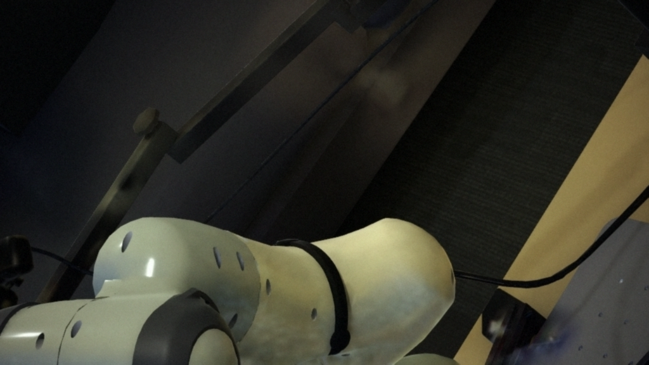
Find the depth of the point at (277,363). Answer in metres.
2.06 metres
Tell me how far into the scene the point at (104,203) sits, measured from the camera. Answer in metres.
2.65 metres
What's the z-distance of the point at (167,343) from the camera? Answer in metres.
1.84 metres
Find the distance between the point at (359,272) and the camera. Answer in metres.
2.11 metres
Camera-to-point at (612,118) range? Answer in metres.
2.75 metres
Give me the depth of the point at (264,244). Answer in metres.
2.07 metres
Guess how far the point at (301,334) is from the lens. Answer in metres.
2.06 metres
